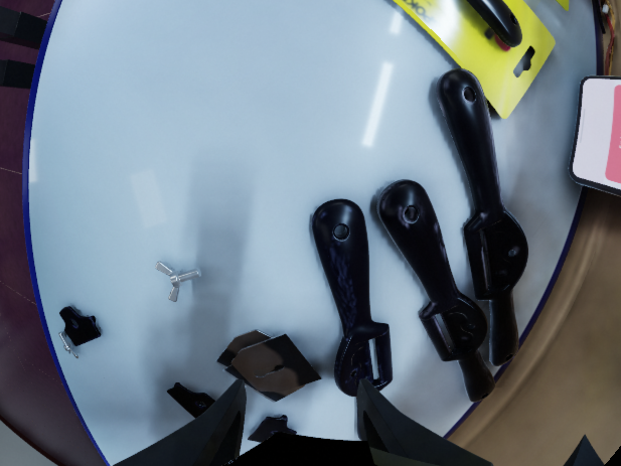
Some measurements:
Question: Say whether the silver wing screw at pixel (173,295) is left of the gripper.
Answer: Yes.

Question: How far above or below the gripper's pointing line is the silver wing screw at pixel (173,295) in the wrist camera image (cm)?
Answer: Up 2.9cm.

Question: For the surface at (600,96), what's the left/right correction for the gripper (cm)?
Answer: Right 19.1cm.

